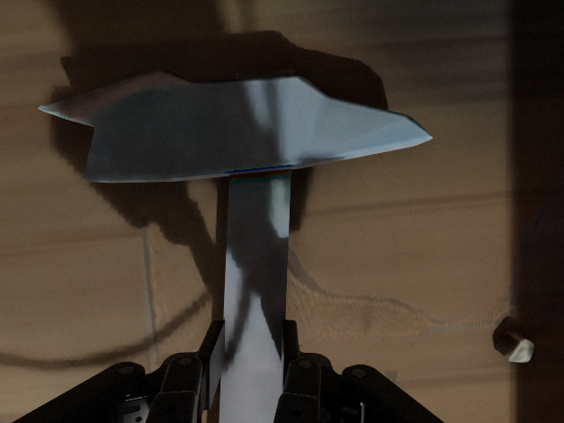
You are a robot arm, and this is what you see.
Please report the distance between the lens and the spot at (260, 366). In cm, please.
16cm
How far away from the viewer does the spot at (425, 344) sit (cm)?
19cm
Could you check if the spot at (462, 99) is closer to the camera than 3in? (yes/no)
no
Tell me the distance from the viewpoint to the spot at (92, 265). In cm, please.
19cm
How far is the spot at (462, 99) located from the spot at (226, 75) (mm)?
136mm
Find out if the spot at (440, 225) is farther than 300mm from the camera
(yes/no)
no
